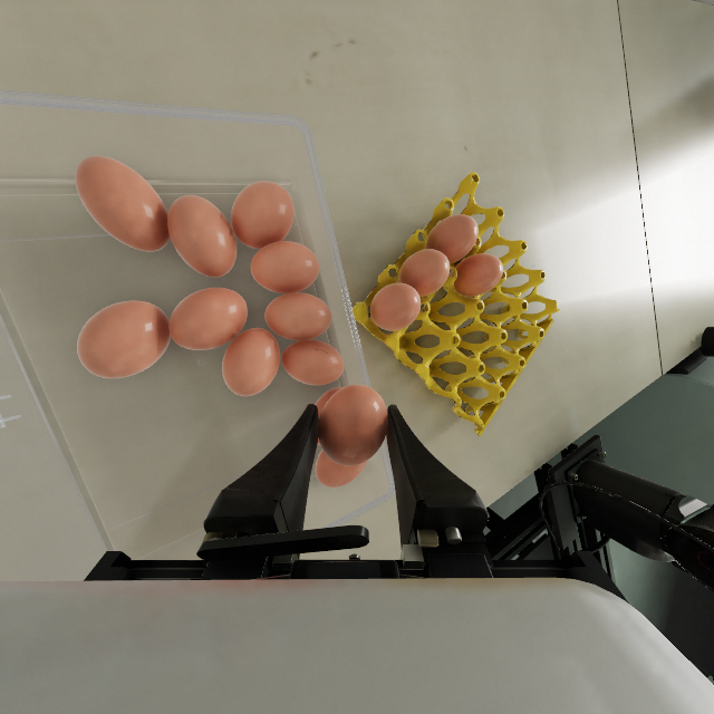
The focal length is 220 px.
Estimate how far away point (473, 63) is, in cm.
27.7
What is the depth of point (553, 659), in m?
0.01
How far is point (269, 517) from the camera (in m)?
0.07
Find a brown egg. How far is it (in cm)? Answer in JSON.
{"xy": [341, 433], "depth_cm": 11.6}
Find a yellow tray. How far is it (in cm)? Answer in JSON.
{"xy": [454, 387], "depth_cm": 24.5}
